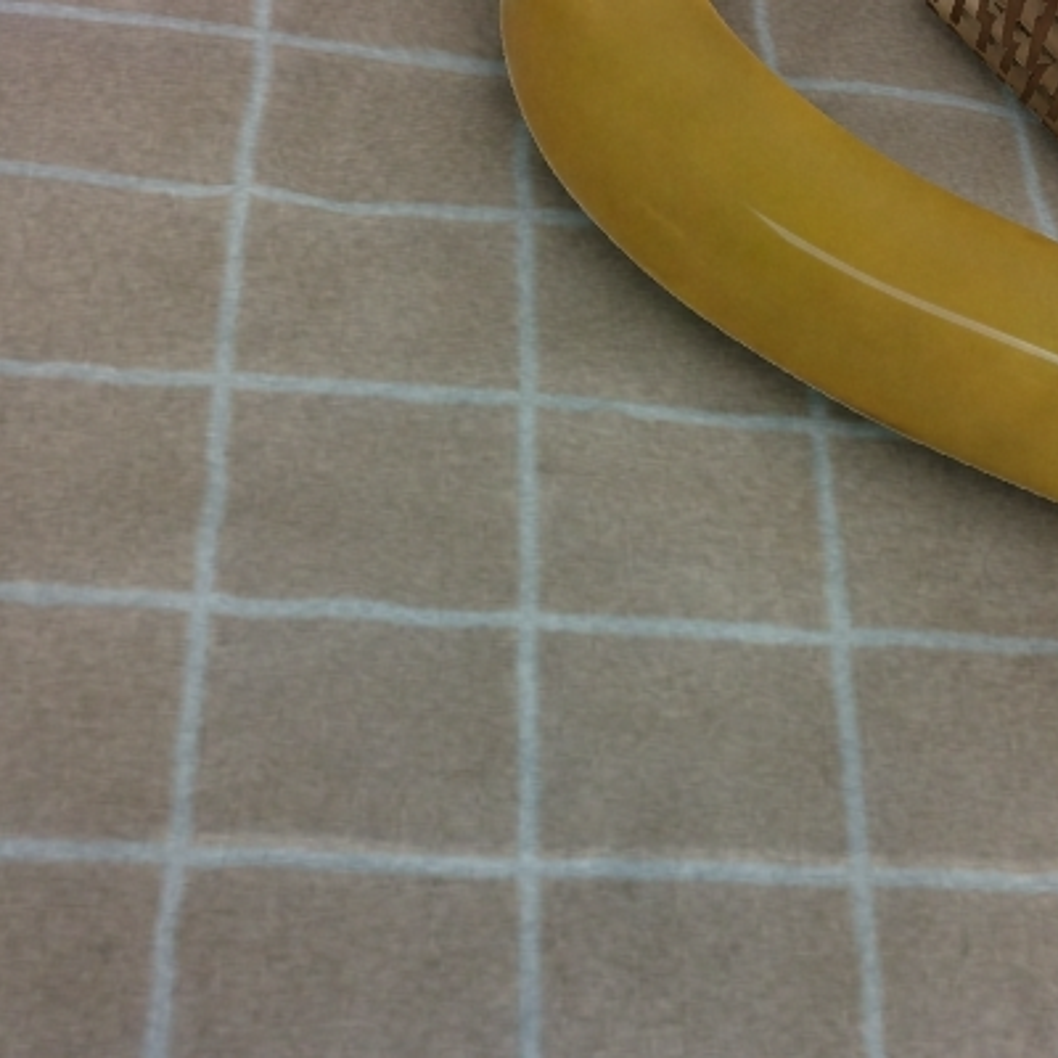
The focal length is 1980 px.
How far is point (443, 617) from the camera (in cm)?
29.2
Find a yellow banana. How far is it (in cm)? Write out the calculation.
Pixel: (897, 273)
Opposite edges: (861, 415), (986, 208)
Size in pixels = √((986 - 861)² + (415 - 208)²) = 242 px
Actual size ≈ 3.7 cm
Distance from the camera = focal length · actual size / size in pixels = 1980 · 3.7 / 242 = 30.3 cm
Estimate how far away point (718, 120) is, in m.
0.306
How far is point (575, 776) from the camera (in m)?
0.282
